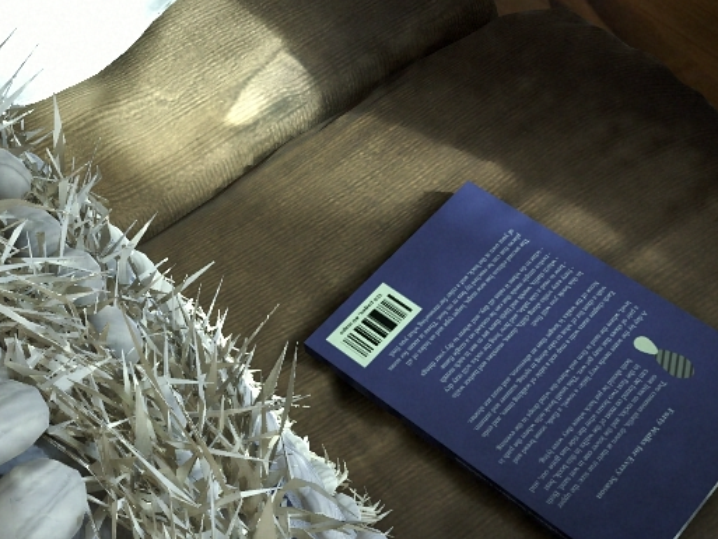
(1) I'm trying to tell which is farther from the camera, point (631, 52) or the blue book @ (612, 405).
Solution: point (631, 52)
(2) I'm trying to tell which is farther from the camera, point (32, 223) or point (657, 415).
Solution: point (657, 415)
(3) I'm trying to tell which is farther from the camera, point (550, 6) or point (73, 335).
Solution: point (550, 6)
(4) What distance is point (659, 500) from the camera at? In centimetres, please. Round it.
Solution: 66
(5) Give the depth of point (377, 426) relative to the camera. In centimetres, please. Round it.
Solution: 71
(6) how far is point (73, 335) from the blue book @ (612, 405) in real life
In centimetres, please. Round it.
Solution: 46
